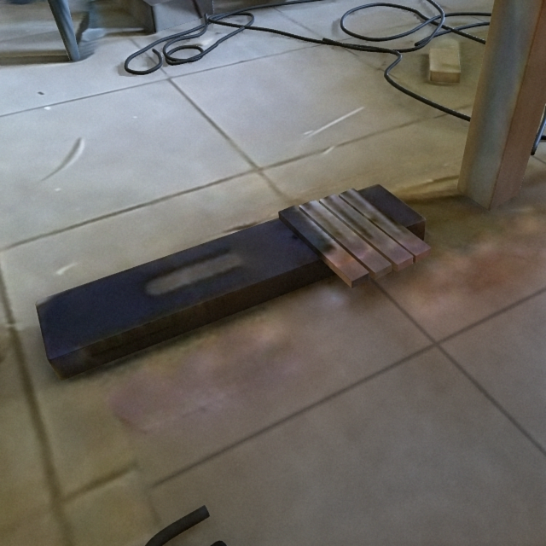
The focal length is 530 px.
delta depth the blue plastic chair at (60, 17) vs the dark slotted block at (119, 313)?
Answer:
439 mm
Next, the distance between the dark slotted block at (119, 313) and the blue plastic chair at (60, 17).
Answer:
682 mm
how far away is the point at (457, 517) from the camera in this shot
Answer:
366 mm
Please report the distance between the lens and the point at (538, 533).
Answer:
358 mm
